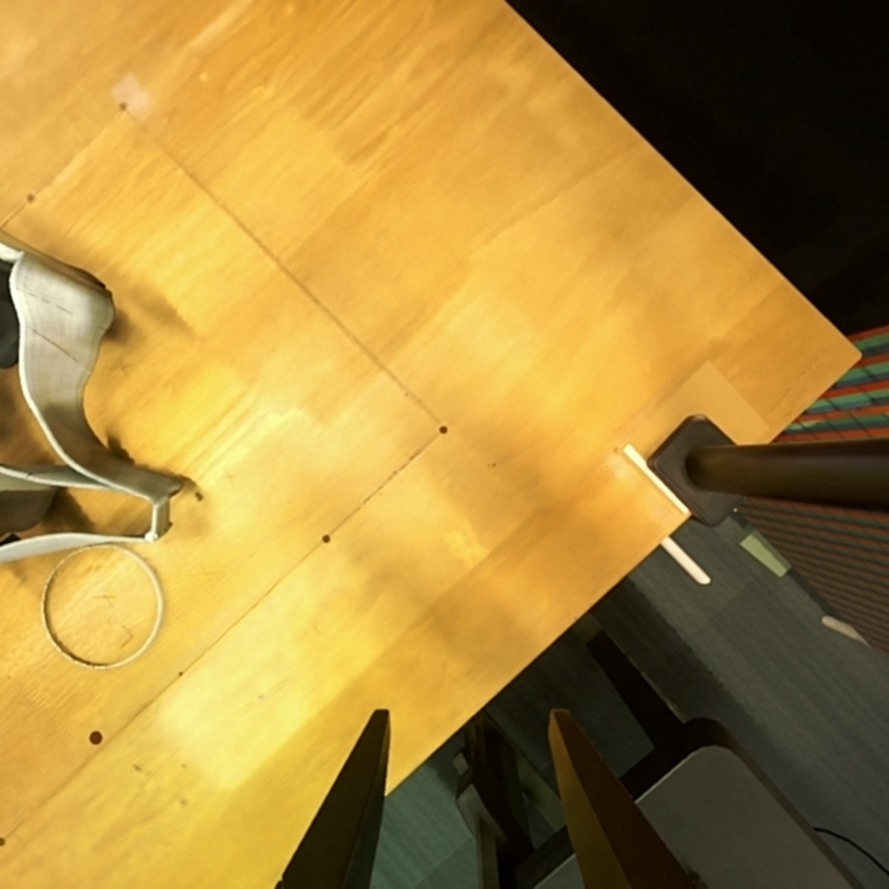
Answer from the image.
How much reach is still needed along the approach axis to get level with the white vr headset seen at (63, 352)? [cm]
Looks like 10.9 centimeters.

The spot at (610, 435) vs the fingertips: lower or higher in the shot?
In the shot, the spot at (610, 435) appears higher than the fingertips.

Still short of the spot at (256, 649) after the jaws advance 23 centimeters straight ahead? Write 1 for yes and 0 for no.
0

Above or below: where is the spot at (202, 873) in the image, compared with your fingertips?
The spot at (202, 873) appears below the fingertips in the image.

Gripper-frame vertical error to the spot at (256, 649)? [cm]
The up/down move of the end effector in its own frame that lines it up with the spot at (256, 649) is 8.5 centimeters down.

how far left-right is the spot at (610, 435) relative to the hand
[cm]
Estimate: 9.7 centimeters to the right.

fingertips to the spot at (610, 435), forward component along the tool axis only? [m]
The spot at (610, 435) is 0.134 meters ahead.

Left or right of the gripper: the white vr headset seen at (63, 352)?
For the white vr headset seen at (63, 352), it's left.

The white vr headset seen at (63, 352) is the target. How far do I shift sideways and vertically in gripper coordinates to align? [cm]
Aligning the claw with the white vr headset seen at (63, 352) in the gripper's own frame takes 20.3 centimeters to the left and 9.7 centimeters up.

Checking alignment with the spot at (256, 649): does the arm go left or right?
Left, I think.

